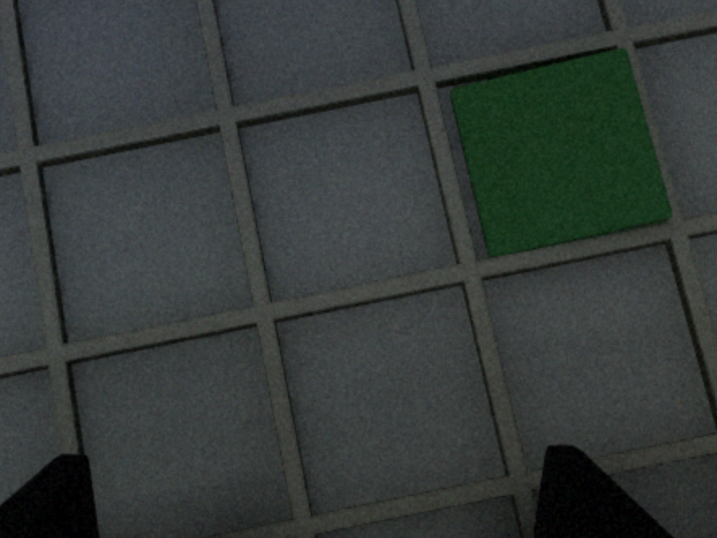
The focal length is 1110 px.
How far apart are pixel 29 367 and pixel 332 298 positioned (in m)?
0.044

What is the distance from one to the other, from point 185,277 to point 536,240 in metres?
0.050

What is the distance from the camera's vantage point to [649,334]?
0.159 metres

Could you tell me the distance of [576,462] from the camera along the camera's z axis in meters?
0.105

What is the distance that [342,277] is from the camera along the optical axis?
16.1 centimetres

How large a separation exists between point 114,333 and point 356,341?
3.5 cm

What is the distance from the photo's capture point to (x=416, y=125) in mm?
165

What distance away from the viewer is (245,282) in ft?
0.526

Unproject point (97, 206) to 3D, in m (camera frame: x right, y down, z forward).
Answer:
(-0.038, -0.009, 0.163)

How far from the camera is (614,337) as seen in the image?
0.521ft

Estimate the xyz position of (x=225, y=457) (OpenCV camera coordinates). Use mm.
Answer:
(-19, 26, 155)

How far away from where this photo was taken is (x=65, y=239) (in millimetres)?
162

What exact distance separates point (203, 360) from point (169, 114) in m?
0.037

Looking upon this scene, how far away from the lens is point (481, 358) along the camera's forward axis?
156 mm
